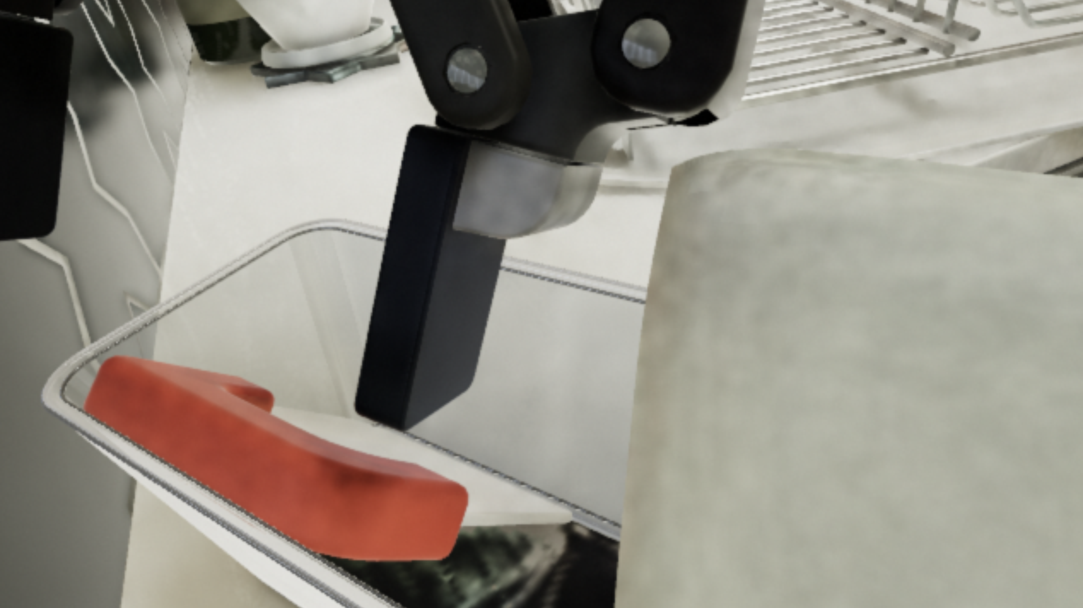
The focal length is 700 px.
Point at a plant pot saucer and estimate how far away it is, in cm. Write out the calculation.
Location: (279, 58)
Opposite edges: (263, 59), (392, 30)
Span in the image = √((392 - 263)² + (59 - 30)²) = 132 px
True span ≈ 10.5 cm
Depth = focal length · true span / span in the image = 700 · 10.5 / 132 = 55.7 cm
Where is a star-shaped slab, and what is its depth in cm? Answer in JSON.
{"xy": [337, 69], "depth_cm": 52.8}
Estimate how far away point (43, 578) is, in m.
0.138
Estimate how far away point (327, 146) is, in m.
0.414
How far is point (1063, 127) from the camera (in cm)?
29.4
